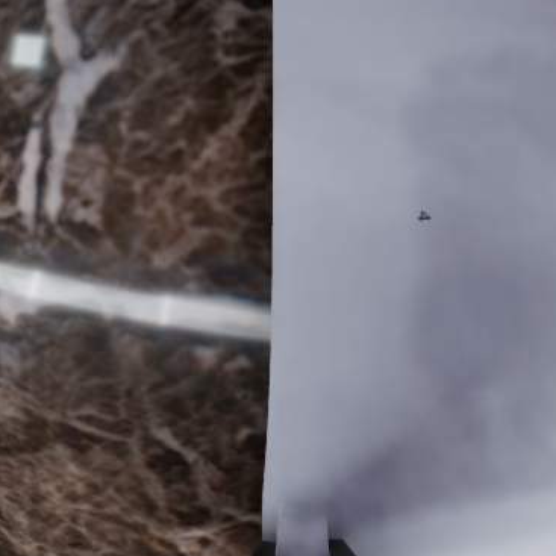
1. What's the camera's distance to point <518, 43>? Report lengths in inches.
2.7 inches
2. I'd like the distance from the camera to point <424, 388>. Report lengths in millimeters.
80 millimeters
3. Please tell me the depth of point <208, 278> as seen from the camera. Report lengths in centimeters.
8.1 centimeters
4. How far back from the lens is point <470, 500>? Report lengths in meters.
0.091 meters
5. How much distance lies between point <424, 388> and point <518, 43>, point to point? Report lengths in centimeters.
6.2 centimeters
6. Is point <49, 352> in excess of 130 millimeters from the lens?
no
